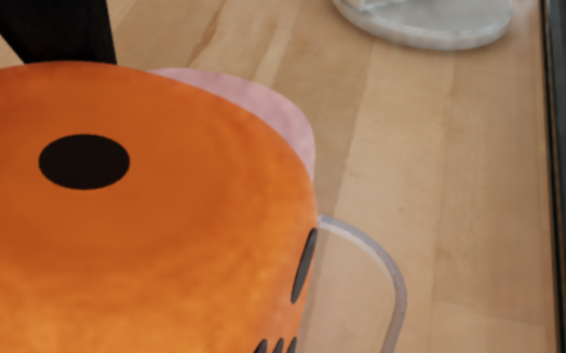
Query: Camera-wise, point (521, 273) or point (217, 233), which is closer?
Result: Point (217, 233), it seems.
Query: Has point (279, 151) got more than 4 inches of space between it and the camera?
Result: yes
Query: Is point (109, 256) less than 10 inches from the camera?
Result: yes
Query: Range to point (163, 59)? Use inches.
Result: About 20.5 inches.
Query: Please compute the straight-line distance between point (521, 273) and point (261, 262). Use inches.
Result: roughly 10.4 inches
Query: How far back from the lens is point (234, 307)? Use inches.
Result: The camera is 6.4 inches from point (234, 307).
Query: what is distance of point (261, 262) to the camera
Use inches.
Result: Close to 6.7 inches.
